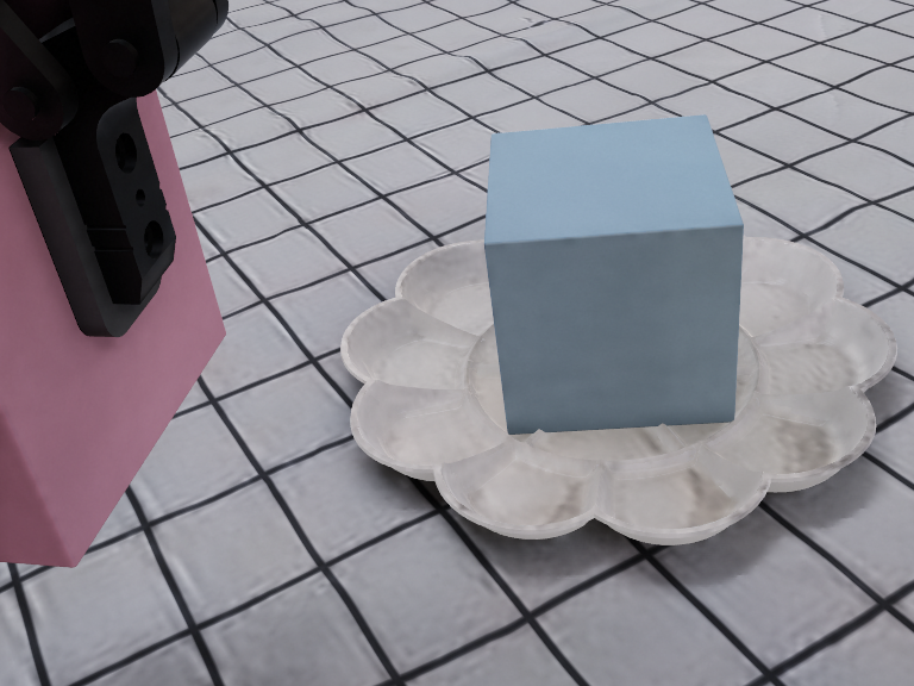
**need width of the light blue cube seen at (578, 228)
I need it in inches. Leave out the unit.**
2.7

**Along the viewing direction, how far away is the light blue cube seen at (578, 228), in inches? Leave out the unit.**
11.2

